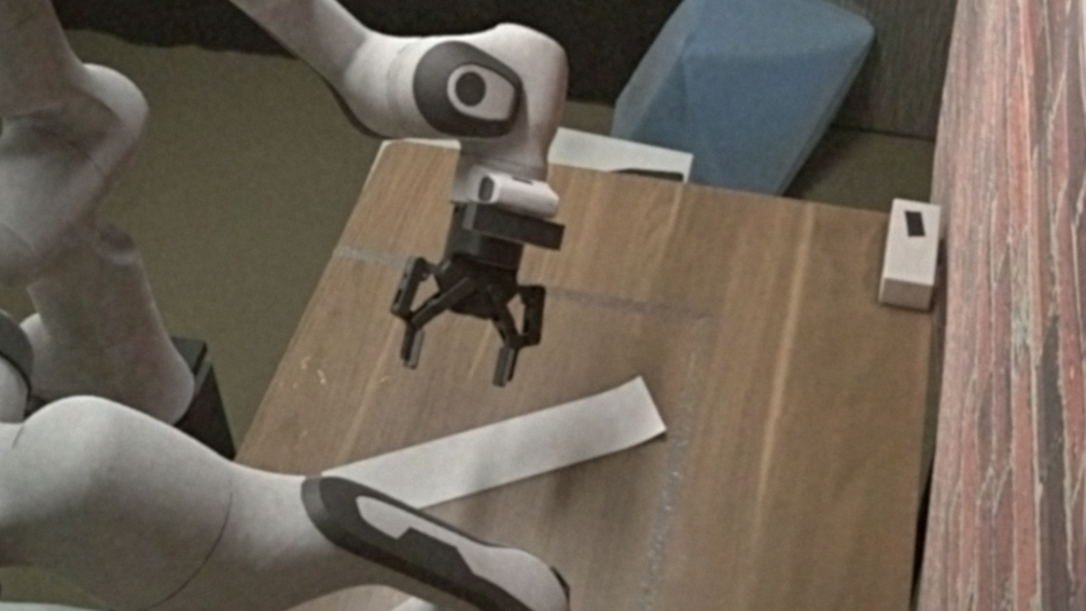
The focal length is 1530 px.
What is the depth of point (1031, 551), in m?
0.844
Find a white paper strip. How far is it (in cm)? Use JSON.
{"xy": [446, 471], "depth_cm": 164.2}
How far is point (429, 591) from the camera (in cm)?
102.9
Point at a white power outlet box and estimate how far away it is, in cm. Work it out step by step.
Position in the image: (914, 288)
Edge pixels: (885, 250), (937, 258)
Apparent size = √((937 - 885)² + (258 - 250)²) = 53 px
Real size ≈ 6.2 cm
Distance from the camera = focal length × real size / apparent size = 1530 × 6.2 / 53 = 179.0 cm
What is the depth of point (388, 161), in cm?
198.9
